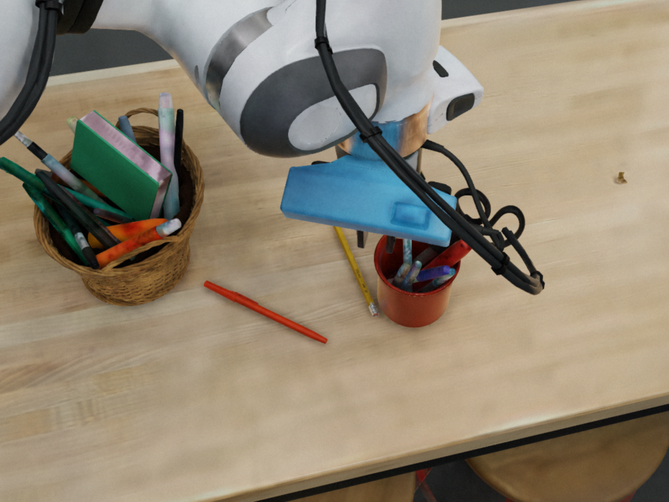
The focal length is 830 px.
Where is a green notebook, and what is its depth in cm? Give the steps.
Location: (115, 178)
Edge pixels: (75, 133), (163, 204)
Apparent size = √((163 − 75)² + (204 − 133)²) = 113 px
True size ≈ 10.8 cm
Depth = focal length × true size / apparent size = 830 × 10.8 / 113 = 79.3 cm
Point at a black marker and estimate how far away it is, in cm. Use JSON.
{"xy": [106, 243], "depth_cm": 80.9}
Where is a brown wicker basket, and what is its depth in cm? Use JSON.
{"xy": [151, 276], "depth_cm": 84.9}
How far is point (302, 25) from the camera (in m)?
0.535
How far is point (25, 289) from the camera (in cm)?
91.0
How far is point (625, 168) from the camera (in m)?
1.036
